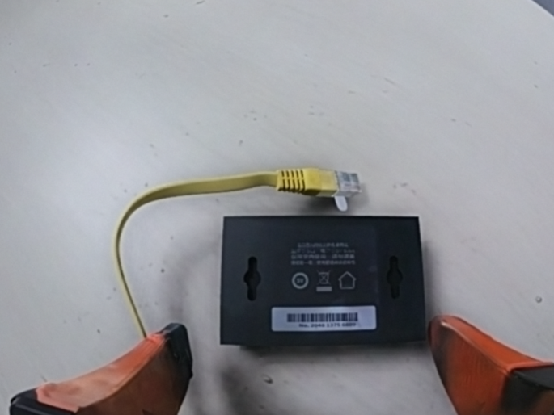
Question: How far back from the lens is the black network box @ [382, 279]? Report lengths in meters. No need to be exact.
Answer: about 0.13 m

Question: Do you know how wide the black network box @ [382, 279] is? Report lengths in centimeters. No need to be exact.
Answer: about 5 cm

